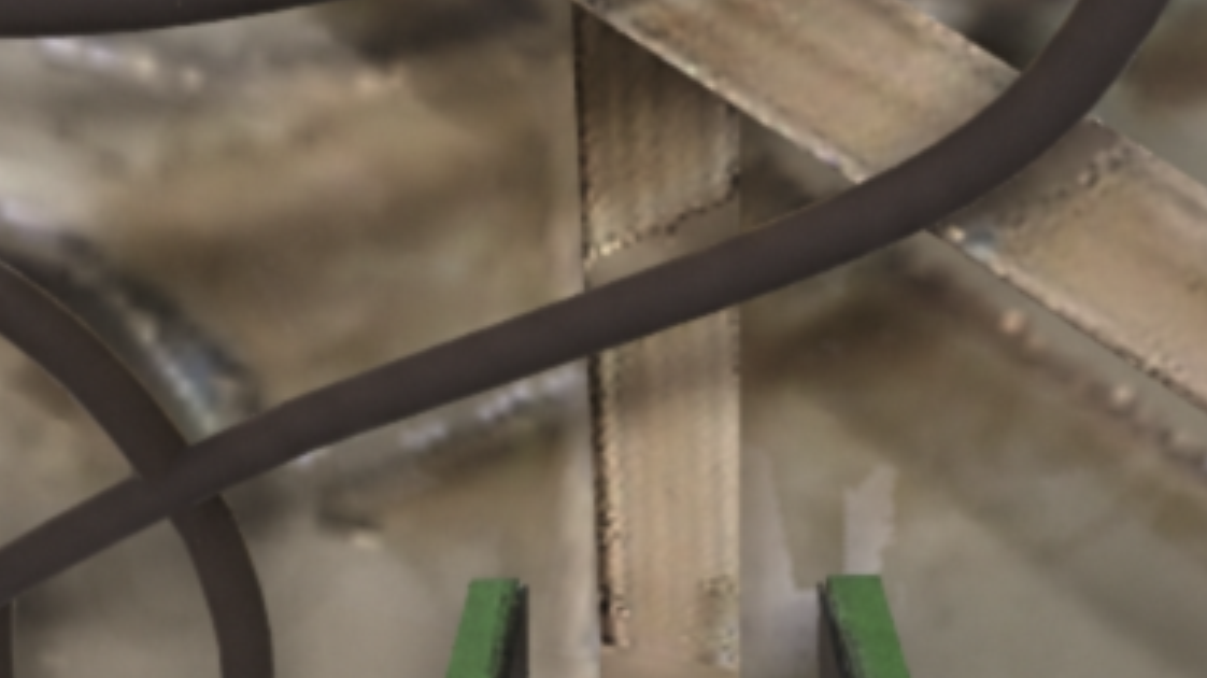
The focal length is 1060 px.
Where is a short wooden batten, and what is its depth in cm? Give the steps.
Position in the image: (666, 534)
Endpoints: (594, 498), (738, 498)
Size in pixels = 738 − 594 = 144 px
Actual size ≈ 2.1 cm
Distance = focal length × actual size / size in pixels = 1060 × 2.1 / 144 = 15.5 cm
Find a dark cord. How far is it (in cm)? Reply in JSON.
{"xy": [1, 1], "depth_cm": 9.5}
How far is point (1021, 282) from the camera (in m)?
0.114
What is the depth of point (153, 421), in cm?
13.6
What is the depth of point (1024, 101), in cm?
10.2
